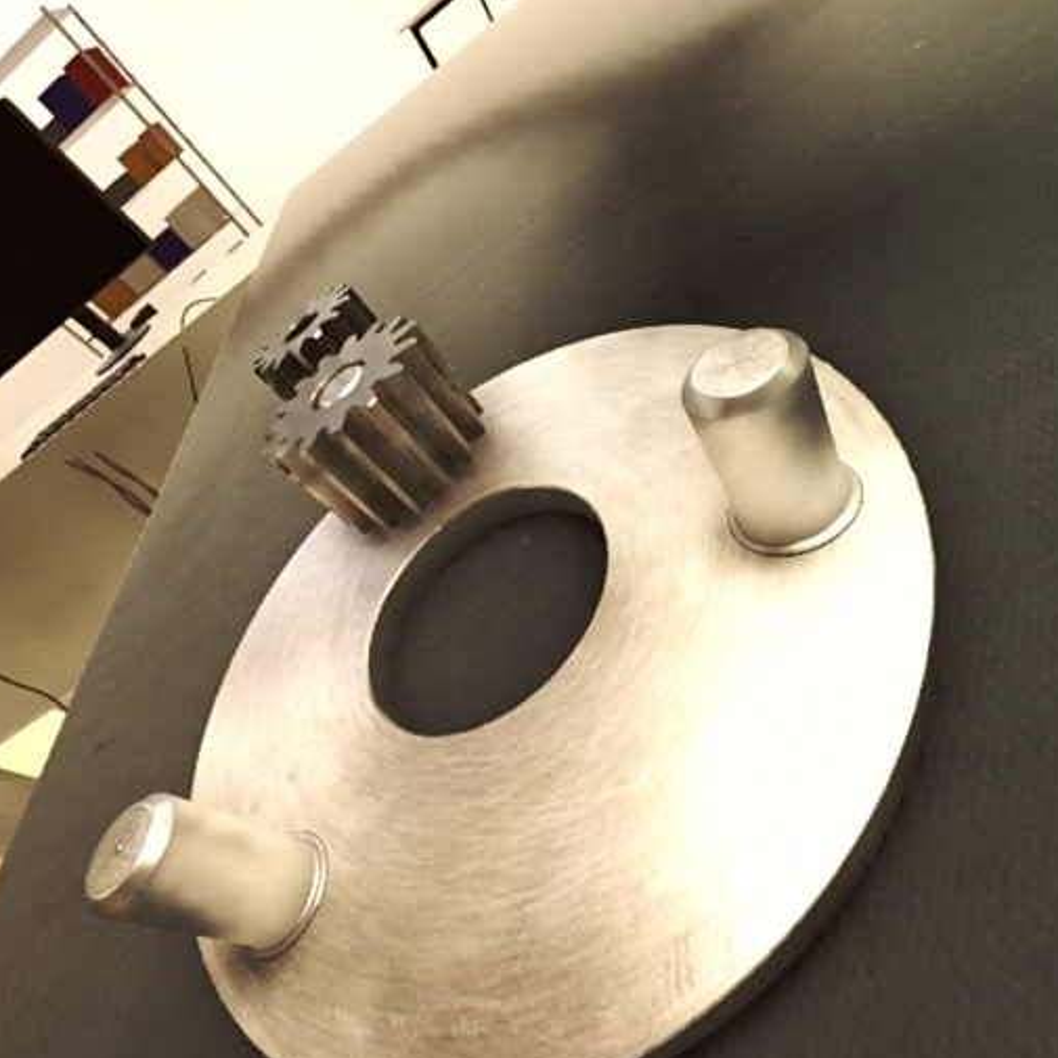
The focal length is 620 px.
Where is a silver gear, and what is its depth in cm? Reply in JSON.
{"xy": [388, 445], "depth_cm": 12.8}
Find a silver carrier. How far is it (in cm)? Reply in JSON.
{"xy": [801, 665], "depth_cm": 7.2}
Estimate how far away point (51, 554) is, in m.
1.183
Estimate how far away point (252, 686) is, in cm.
13.0
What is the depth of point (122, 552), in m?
1.223
